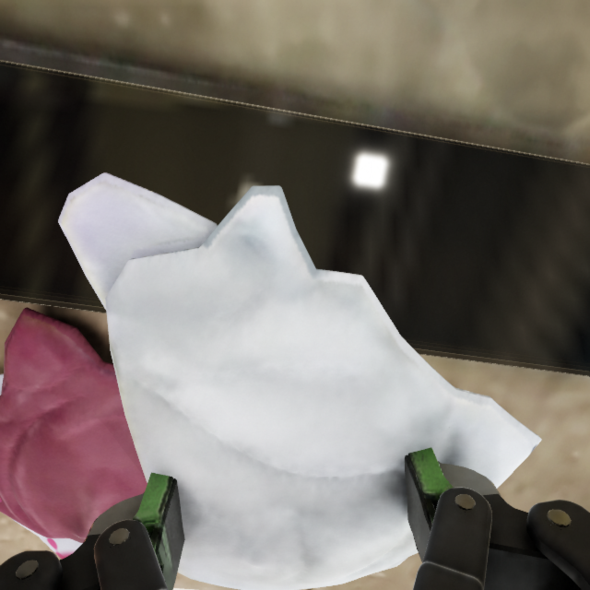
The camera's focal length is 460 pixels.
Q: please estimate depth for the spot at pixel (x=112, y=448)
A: 20.7 cm.
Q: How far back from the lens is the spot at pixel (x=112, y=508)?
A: 12.1 cm.
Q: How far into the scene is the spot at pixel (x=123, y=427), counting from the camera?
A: 20.5 cm.
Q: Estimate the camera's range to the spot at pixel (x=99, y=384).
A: 20.1 cm.
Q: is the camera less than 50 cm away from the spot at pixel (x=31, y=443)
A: Yes.
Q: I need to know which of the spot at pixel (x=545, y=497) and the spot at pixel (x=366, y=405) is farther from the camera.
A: The spot at pixel (x=545, y=497).
